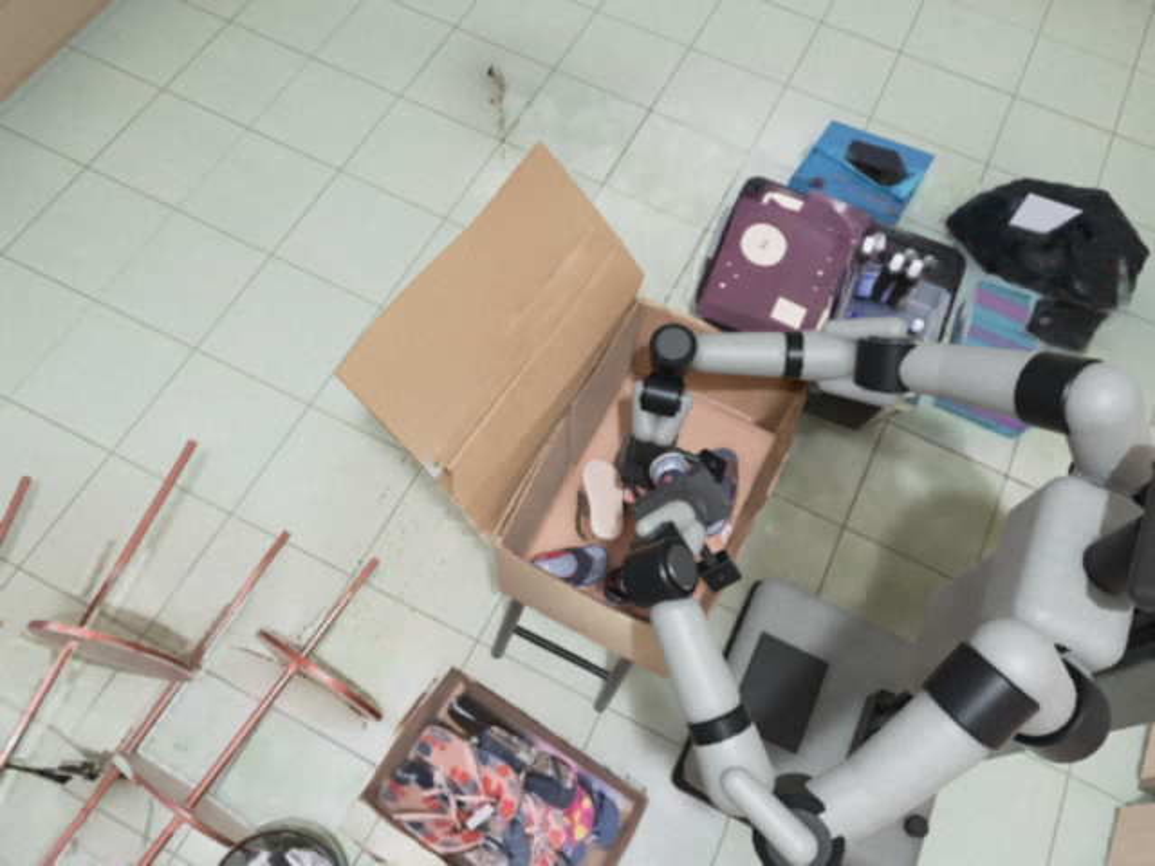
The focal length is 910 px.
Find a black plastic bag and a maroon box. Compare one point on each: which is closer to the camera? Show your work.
Black plastic bag: pixel (1031, 231), depth ≈ 240.5 cm
Maroon box: pixel (798, 253), depth ≈ 205.7 cm
Compare the depths: 205.7 < 240.5
Answer: maroon box
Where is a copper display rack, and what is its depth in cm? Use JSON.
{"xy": [145, 659], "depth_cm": 160.1}
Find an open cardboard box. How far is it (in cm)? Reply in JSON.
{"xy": [471, 699], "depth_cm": 197.7}
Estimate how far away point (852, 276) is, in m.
2.054
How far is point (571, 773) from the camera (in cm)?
184.1
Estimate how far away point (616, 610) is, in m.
1.202
